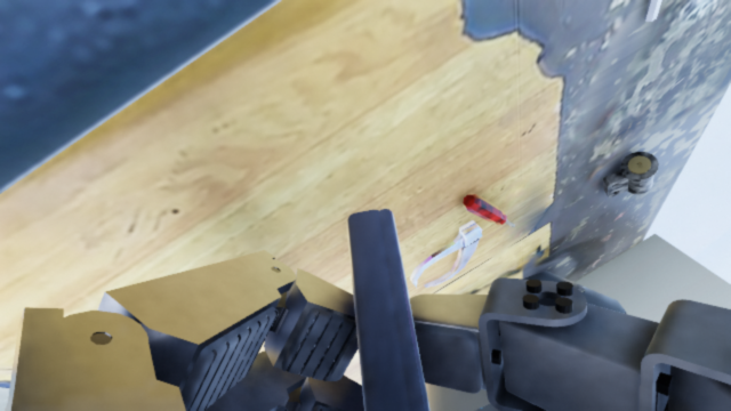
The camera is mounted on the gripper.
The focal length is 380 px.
* **depth reading for the small metal mechanism @ (x=633, y=171):** 281mm.
* **est. distance the silver caliper @ (x=468, y=234) to the small metal mechanism @ (x=633, y=171):** 137mm.
* **lens-to-silver caliper @ (x=468, y=234) distance:** 258mm.
* **the spot at pixel (x=511, y=140) ↔ the spot at pixel (x=328, y=209) distance:** 110mm.
* **the spot at pixel (x=511, y=140) z distance from camera:** 213mm.
* **the spot at pixel (x=595, y=120) ↔ the spot at pixel (x=165, y=70) distance:** 246mm.
* **front-most of the spot at pixel (x=652, y=314), the spot at pixel (x=165, y=70):** The spot at pixel (x=165, y=70).
* **the spot at pixel (x=595, y=120) z-depth:** 235mm.
